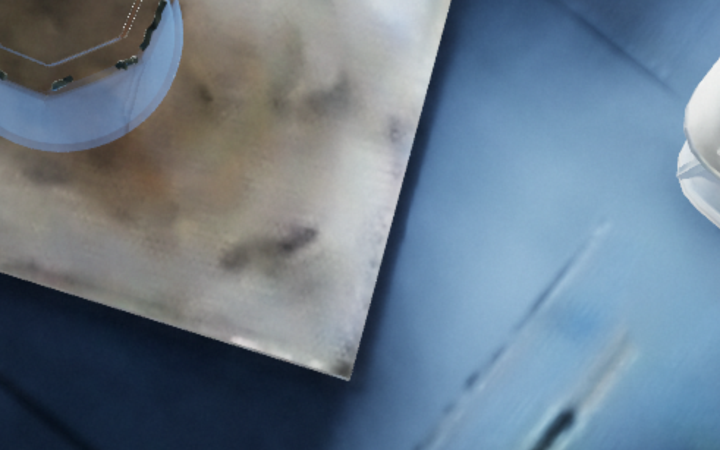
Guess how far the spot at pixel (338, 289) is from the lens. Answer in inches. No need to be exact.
In camera coordinates, the spot at pixel (338, 289) has a depth of 32 inches.
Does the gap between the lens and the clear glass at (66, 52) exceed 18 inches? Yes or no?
yes
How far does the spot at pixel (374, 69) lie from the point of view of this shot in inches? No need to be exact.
The camera sees the spot at pixel (374, 69) at a depth of 32 inches.
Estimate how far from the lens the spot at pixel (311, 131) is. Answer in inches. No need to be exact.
The camera is separated from the spot at pixel (311, 131) by 32 inches.
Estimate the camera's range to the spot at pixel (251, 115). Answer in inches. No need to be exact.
From the viewpoint of this photo, the spot at pixel (251, 115) is 32 inches away.
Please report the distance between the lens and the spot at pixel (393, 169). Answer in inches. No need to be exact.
The camera is separated from the spot at pixel (393, 169) by 32 inches.
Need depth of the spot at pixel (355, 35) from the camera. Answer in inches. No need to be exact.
The spot at pixel (355, 35) lies at roughly 32 inches from the camera.
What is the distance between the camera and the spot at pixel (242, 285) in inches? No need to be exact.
The distance between the lens and the spot at pixel (242, 285) is 32 inches.
